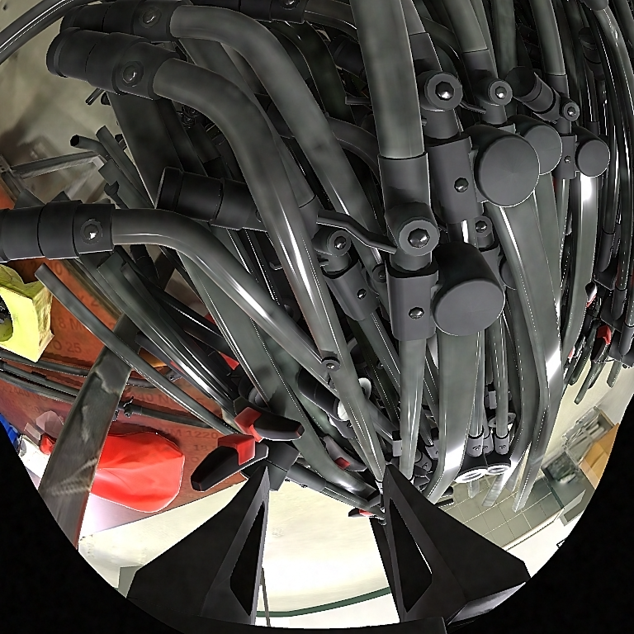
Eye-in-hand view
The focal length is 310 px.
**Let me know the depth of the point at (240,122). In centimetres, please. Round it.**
Around 11cm.

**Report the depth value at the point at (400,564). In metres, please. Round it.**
Maybe 0.09m.

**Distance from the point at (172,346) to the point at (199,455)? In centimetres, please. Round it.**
I get 58cm.

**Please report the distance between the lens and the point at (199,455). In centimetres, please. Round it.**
74cm, roughly.

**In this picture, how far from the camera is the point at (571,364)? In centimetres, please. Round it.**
Maybe 59cm.

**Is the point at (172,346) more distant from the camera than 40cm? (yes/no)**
no

